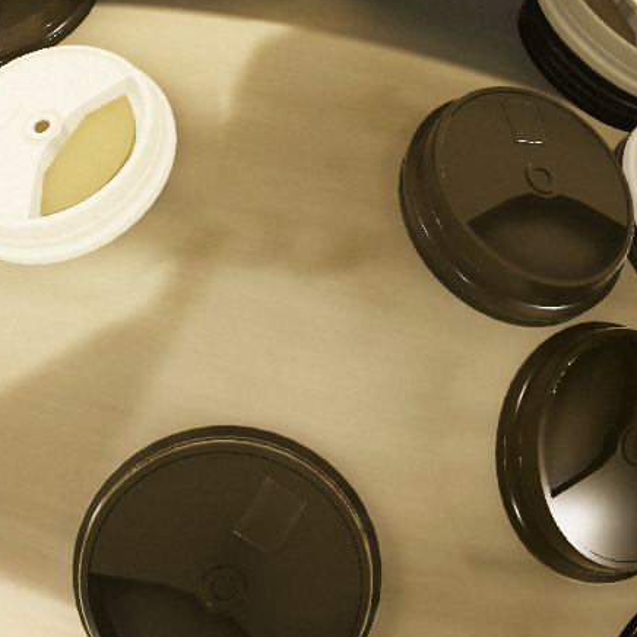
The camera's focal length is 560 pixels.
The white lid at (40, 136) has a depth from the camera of 17 centimeters.
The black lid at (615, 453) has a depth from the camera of 16 centimeters.
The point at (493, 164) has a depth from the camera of 18 centimeters.
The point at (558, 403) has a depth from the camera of 18 centimeters.
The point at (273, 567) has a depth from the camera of 14 centimeters.
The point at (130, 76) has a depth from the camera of 18 centimeters.
